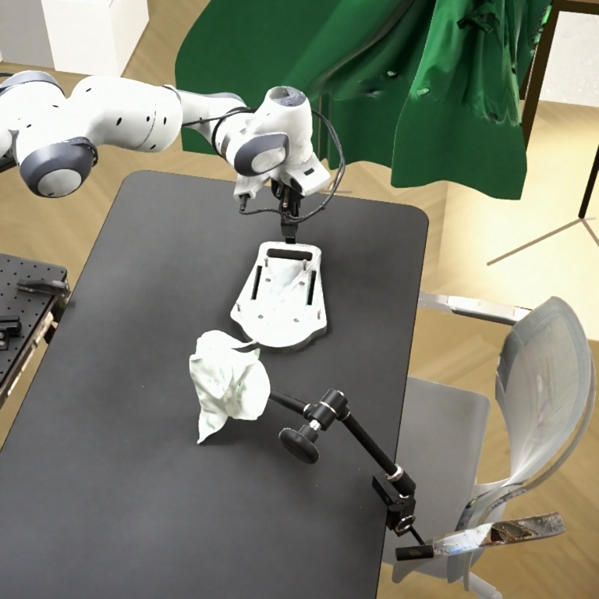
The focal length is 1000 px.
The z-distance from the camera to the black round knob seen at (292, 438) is 5.0 ft.
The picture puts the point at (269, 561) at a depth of 5.4 ft.
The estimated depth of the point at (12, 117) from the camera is 5.0 ft.
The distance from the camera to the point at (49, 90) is 5.2 ft.
